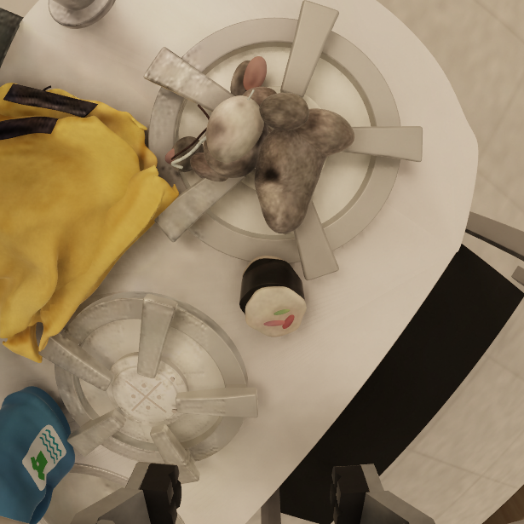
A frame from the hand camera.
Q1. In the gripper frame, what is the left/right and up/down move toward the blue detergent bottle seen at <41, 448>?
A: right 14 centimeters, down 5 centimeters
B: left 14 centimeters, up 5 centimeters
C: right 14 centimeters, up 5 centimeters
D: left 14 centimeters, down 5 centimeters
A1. D

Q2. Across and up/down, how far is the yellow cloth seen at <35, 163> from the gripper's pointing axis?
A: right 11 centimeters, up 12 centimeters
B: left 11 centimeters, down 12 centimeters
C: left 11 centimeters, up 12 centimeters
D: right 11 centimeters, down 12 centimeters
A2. C

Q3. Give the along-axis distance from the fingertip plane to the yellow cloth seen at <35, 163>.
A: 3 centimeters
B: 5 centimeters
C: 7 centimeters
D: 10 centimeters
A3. C

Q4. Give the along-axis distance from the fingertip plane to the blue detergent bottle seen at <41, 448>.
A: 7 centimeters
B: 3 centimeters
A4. A

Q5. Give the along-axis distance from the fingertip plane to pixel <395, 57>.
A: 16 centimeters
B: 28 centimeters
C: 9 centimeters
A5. C

